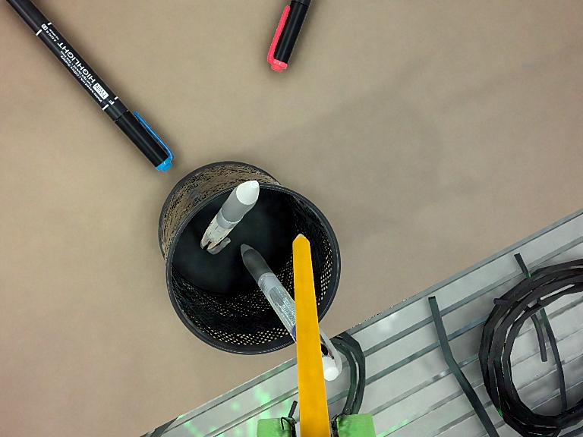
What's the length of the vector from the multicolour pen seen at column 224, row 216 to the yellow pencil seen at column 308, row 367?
Roughly 15 centimeters
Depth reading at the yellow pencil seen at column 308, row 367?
Roughly 18 centimeters
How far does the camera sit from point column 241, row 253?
Roughly 41 centimeters
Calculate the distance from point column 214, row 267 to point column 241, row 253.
Roughly 2 centimeters
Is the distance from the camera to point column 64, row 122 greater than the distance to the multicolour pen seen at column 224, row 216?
Yes
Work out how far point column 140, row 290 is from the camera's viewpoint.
Roughly 41 centimeters
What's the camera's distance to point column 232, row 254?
Roughly 42 centimeters
